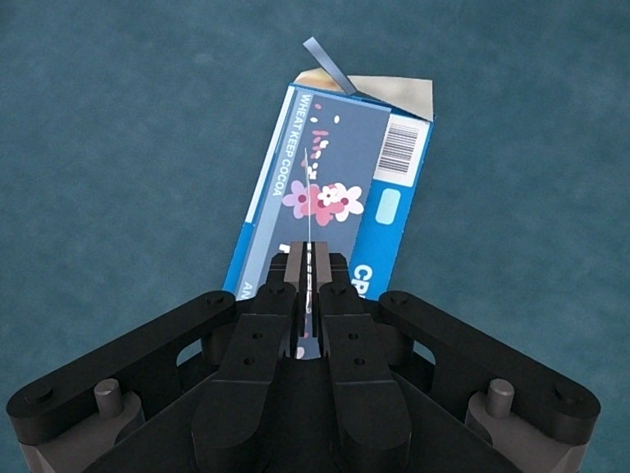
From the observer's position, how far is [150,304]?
29.7 cm

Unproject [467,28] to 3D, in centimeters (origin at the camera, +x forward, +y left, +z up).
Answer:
(33.3, -12.6, 17.1)

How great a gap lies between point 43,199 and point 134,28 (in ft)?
0.511

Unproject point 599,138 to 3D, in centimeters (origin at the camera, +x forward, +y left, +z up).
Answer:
(31.8, -22.2, 7.7)

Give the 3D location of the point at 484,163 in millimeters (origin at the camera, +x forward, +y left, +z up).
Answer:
(314, -131, 57)

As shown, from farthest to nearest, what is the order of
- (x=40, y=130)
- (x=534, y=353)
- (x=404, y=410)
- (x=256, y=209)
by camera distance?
(x=40, y=130) → (x=534, y=353) → (x=256, y=209) → (x=404, y=410)

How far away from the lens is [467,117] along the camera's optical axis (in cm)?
32.1

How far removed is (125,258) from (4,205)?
10.3cm

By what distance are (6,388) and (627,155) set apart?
492mm

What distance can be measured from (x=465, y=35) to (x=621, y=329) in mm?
254

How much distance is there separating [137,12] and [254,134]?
0.146 m

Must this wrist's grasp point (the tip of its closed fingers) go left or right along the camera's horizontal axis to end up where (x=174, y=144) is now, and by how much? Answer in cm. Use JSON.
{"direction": "left", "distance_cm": 10.7}

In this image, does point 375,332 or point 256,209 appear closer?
point 375,332

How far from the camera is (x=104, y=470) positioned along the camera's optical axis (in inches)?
2.82

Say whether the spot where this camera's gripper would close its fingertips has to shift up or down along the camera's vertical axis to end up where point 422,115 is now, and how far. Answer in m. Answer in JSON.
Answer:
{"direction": "up", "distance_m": 0.089}

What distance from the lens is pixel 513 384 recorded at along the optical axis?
0.089 m

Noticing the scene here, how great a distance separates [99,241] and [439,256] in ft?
0.834

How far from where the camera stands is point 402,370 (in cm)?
12.2

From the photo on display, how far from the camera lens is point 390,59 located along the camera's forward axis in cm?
32.9

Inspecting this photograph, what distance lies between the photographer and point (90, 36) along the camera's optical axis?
1.090 feet

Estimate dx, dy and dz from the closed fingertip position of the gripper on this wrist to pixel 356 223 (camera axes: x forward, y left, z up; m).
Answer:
(0.046, -0.024, 0.020)

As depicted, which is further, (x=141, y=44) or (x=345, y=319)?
(x=141, y=44)

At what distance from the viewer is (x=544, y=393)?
0.285ft

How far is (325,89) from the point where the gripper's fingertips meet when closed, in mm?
146

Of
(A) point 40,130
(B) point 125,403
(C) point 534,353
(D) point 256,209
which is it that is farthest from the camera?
(A) point 40,130

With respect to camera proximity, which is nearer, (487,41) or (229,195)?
(229,195)

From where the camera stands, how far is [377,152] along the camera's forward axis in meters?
0.218
